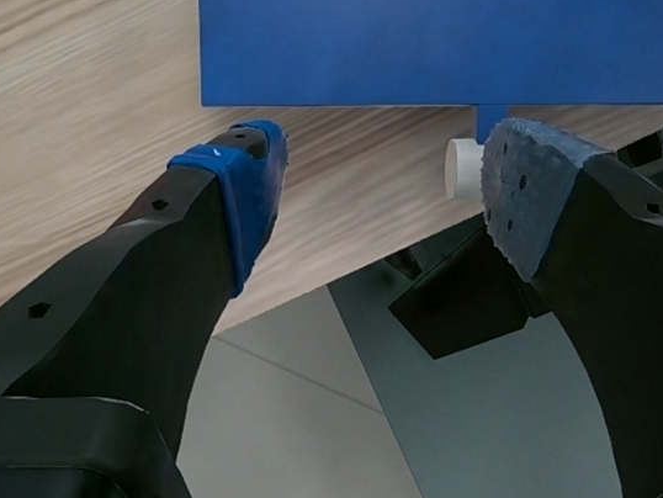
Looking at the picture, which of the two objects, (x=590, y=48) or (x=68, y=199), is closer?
(x=590, y=48)

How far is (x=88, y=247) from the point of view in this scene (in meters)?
0.06

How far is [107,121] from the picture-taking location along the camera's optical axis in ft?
0.62

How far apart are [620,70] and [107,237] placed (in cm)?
13.4

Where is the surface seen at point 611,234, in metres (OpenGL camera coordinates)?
(0.043, 0.002, -0.080)

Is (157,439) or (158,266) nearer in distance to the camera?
(157,439)

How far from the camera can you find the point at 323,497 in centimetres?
92.3

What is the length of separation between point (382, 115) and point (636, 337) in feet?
0.41

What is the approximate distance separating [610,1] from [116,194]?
0.17 m

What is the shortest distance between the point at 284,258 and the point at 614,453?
0.12 metres

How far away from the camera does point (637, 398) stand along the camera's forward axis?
0.263ft

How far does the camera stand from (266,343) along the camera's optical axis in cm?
91.7

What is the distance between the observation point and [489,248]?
0.67m

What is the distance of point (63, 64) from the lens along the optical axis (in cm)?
18.9

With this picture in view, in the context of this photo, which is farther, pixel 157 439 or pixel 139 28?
pixel 139 28

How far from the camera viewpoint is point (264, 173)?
0.315ft

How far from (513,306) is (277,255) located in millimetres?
548

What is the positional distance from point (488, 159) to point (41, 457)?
95 millimetres

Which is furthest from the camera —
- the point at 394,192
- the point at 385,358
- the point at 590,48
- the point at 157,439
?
the point at 385,358

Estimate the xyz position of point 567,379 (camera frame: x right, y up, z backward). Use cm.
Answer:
(30.3, -16.7, -68.2)

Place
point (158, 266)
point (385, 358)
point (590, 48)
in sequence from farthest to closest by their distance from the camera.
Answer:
point (385, 358)
point (590, 48)
point (158, 266)

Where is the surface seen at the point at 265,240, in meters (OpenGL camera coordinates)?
(-0.014, 0.002, -0.109)

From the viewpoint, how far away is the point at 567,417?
68.4cm
